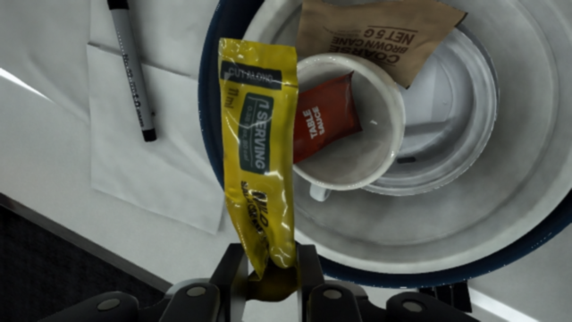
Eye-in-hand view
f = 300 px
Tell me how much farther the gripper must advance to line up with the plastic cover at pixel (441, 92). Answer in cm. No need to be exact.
3 cm from the fingertips.
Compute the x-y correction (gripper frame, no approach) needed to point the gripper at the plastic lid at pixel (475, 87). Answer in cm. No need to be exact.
Aligning the claw with the plastic lid at pixel (475, 87) in gripper coordinates takes 9 cm to the right and 8 cm up.
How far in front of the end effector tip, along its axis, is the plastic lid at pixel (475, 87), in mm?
14 mm from the fingertips.
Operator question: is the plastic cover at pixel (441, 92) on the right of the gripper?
Yes
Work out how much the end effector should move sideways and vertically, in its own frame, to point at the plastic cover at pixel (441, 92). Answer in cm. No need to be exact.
The in-plane displacement from the gripper axis to the plastic cover at pixel (441, 92) amounts to 8 cm to the right and 8 cm up.
